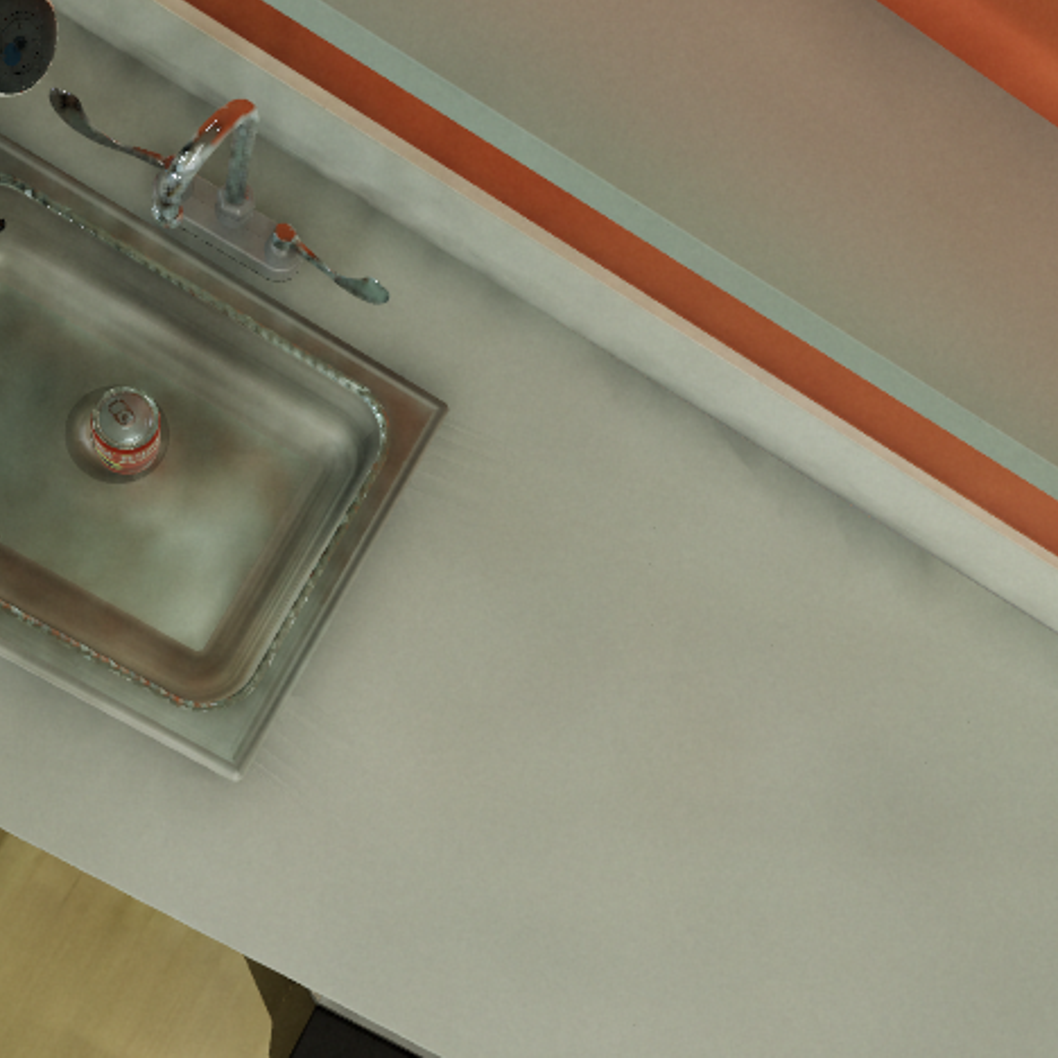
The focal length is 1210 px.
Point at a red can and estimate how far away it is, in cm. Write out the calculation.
Location: (114, 414)
Edges: (92, 430), (159, 430)
Size in pixels = 159 - 92 = 67 px
True size ≈ 5.4 cm
Distance from the camera = focal length × true size / size in pixels = 1210 × 5.4 / 67 = 97.5 cm
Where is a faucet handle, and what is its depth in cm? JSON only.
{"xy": [71, 107], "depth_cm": 93.0}
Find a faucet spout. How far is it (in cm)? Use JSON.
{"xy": [236, 184], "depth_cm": 95.2}
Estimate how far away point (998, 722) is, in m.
1.155
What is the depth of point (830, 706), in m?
1.114
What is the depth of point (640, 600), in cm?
108.5
